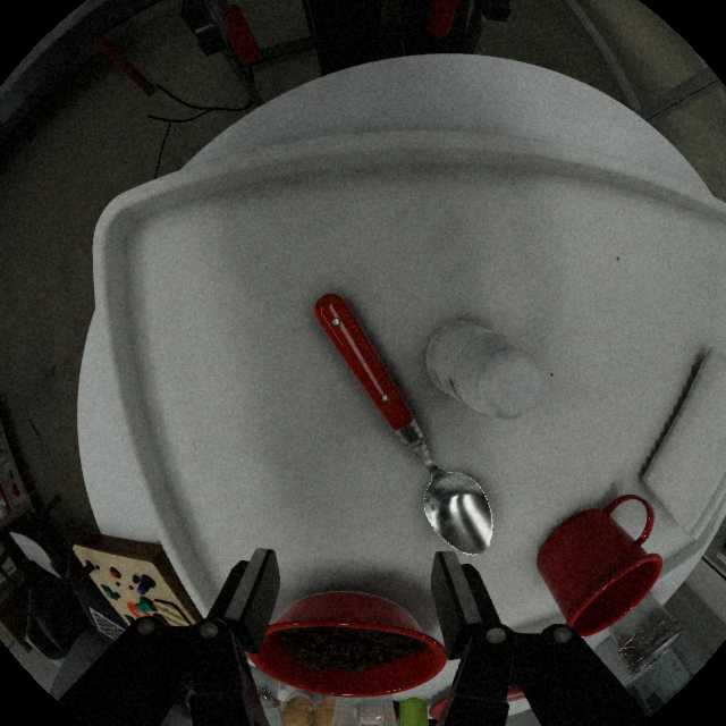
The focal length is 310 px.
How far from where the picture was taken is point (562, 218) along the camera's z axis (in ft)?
0.539

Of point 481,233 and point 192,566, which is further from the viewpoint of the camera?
point 192,566

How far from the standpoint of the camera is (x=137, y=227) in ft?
0.546

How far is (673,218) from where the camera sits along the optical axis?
0.157m

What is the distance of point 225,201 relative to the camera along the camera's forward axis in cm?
16.7

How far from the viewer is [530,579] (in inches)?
8.38

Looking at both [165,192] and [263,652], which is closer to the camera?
[165,192]

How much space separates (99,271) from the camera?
14.8 centimetres

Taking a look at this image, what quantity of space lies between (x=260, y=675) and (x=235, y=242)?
0.481 metres

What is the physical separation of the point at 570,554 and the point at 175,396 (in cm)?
30.7

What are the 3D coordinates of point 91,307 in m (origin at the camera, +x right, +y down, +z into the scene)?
(-1.087, -0.220, 0.913)

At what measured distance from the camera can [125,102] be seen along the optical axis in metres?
0.756

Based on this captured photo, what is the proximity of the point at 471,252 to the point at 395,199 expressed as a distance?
0.179 ft

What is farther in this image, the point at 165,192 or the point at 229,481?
the point at 229,481

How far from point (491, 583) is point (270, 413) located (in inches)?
9.33

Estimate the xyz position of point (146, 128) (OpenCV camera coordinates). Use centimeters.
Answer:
(-86.1, -93.3, 79.0)

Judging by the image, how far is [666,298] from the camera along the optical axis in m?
0.169
